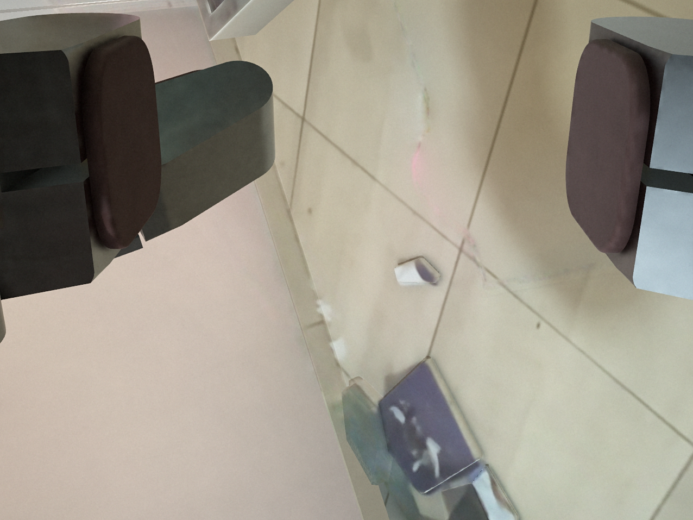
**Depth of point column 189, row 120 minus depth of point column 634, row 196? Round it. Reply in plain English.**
Something like 12 centimetres.

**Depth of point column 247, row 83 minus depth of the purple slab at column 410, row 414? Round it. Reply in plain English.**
Something like -162 centimetres.

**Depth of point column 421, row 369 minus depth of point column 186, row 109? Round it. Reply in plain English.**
Something like 155 centimetres.

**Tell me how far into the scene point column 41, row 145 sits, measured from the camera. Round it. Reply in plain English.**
11 centimetres, roughly.

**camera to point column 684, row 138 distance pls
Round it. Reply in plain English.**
11 centimetres, roughly.

